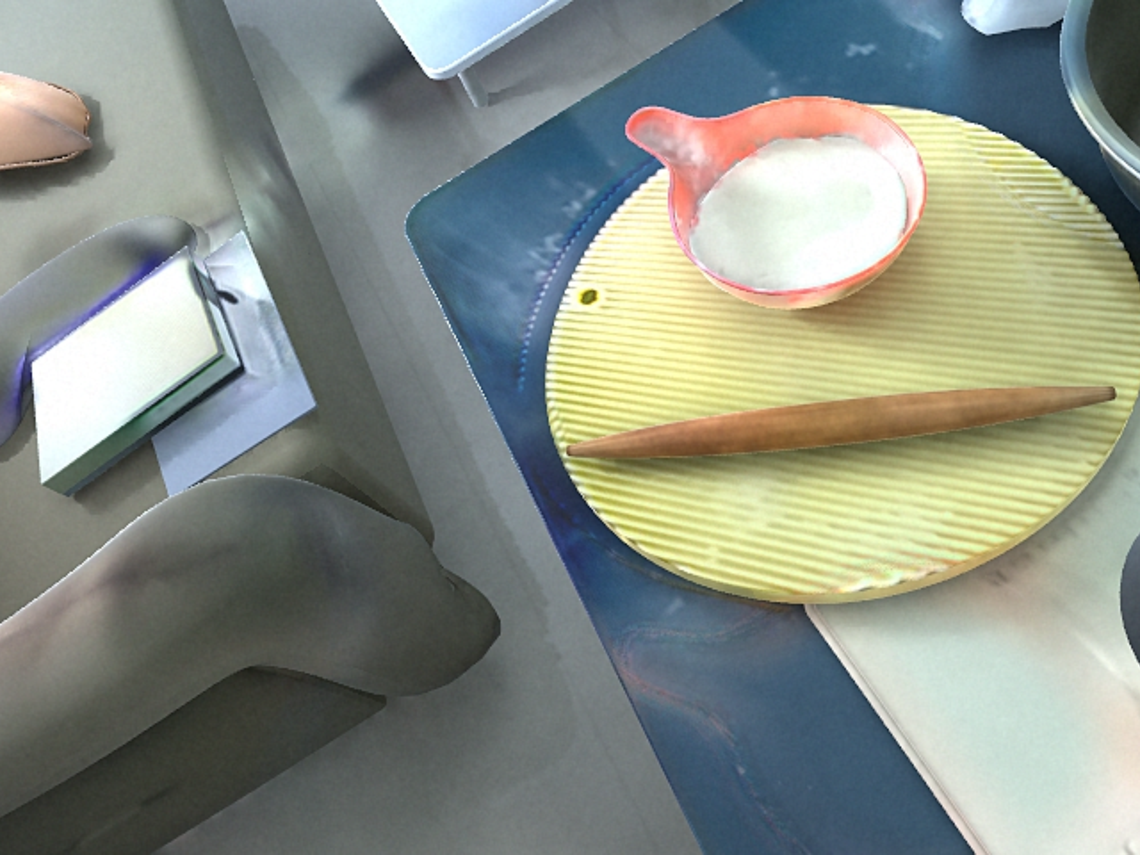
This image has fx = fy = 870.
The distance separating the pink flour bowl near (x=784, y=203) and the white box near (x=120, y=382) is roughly 101.1cm.
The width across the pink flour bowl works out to 17.2cm.
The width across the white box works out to 31.9cm.
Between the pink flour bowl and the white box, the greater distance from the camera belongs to the white box.
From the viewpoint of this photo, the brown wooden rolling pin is 52.2cm away.
